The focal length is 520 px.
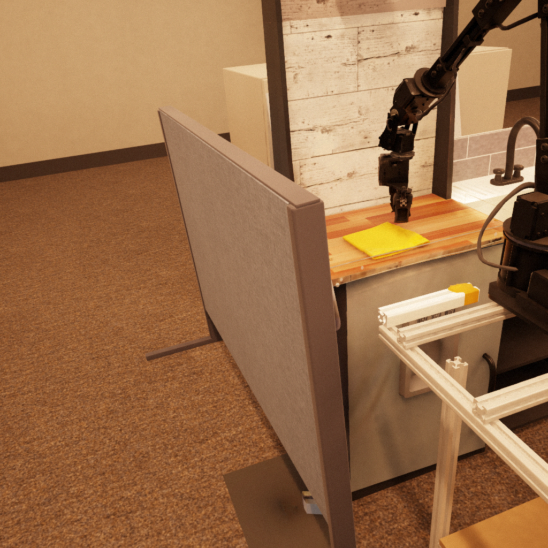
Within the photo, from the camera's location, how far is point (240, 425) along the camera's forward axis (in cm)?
127.7

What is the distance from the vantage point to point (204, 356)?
154.5cm

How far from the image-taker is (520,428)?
1.200m

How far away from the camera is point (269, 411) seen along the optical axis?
1.067 m

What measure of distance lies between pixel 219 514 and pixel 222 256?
52.1 cm

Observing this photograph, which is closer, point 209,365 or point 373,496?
point 373,496

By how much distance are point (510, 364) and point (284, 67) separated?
75.3 cm

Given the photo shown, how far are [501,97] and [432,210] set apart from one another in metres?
1.071

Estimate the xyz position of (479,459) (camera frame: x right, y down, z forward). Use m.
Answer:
(0.443, 0.401, 1.128)

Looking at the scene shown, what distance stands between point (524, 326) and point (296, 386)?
684 mm

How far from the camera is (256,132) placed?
168.6 cm

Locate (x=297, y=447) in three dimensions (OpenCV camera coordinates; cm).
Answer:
(4.2, 30.7, 92.3)

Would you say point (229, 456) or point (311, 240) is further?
point (229, 456)

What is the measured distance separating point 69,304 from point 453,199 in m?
1.413

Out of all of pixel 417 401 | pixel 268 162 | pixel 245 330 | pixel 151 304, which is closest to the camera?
pixel 417 401

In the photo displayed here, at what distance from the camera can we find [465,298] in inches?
28.63

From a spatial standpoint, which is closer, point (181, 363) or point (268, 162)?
point (181, 363)

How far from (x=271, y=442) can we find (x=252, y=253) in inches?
22.88

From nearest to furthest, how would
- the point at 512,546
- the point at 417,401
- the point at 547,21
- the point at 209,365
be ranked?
1. the point at 547,21
2. the point at 512,546
3. the point at 417,401
4. the point at 209,365

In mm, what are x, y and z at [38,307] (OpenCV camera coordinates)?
(-853, 123, 1892)

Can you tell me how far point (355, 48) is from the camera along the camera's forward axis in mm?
913

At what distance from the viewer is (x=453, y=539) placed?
784 millimetres

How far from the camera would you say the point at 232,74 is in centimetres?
179.5
